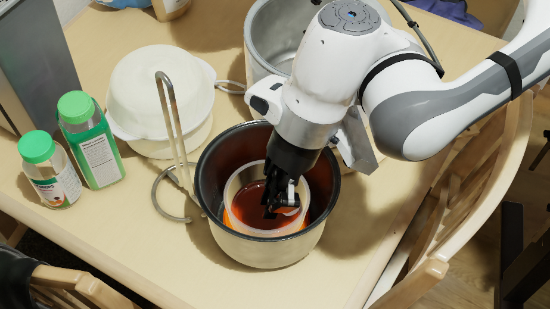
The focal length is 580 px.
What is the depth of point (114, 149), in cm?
103.8
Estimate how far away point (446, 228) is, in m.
1.221
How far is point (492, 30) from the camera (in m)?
1.754
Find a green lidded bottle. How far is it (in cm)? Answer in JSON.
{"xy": [101, 144], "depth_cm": 100.5}
